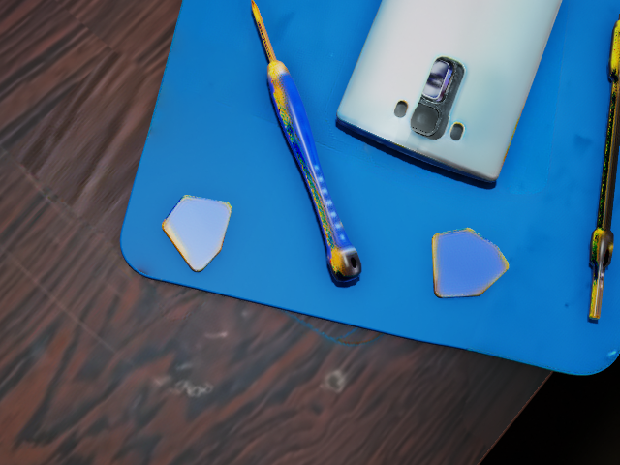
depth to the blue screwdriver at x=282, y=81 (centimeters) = 54.1
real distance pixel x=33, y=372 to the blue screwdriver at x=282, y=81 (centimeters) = 14.9
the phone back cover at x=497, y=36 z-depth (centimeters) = 55.6
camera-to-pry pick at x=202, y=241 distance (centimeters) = 52.8
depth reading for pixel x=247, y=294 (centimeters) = 52.7
